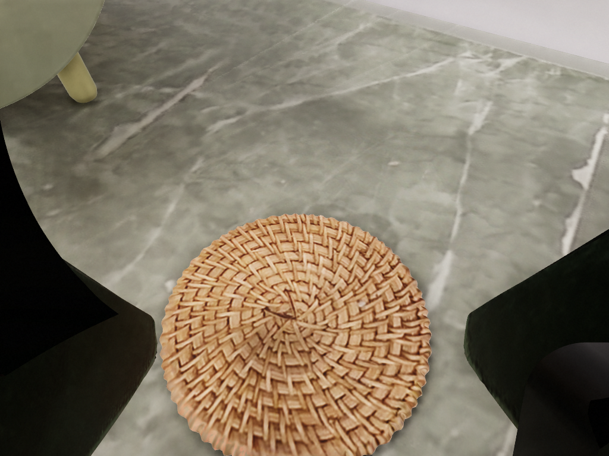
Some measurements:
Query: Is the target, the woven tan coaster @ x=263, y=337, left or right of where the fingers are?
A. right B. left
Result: B
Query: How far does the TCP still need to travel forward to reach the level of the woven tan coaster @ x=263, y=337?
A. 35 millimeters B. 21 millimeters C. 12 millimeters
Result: A
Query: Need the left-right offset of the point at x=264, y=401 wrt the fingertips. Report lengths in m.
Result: Left: 0.016 meters
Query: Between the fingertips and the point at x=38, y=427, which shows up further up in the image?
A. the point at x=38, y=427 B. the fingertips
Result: B
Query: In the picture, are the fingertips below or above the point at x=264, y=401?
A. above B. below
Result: A
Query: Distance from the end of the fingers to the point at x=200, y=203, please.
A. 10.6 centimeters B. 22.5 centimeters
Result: A
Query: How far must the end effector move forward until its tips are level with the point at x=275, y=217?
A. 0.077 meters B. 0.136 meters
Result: A
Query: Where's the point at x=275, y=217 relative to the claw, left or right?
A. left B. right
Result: A
